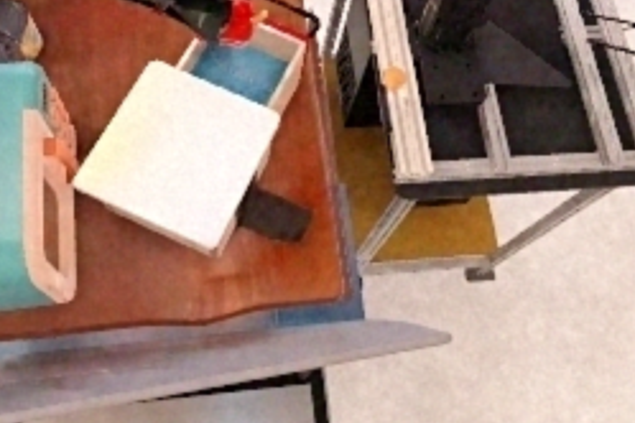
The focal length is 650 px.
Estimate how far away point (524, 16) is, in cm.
83.1
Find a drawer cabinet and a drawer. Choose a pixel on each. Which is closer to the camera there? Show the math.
Drawer cabinet: at (205, 154), depth ~ 63.3 cm
Drawer: at (266, 36), depth ~ 72.2 cm
Comparison: 63.3 < 72.2
Answer: drawer cabinet
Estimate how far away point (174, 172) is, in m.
0.624
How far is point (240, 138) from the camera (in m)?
0.642
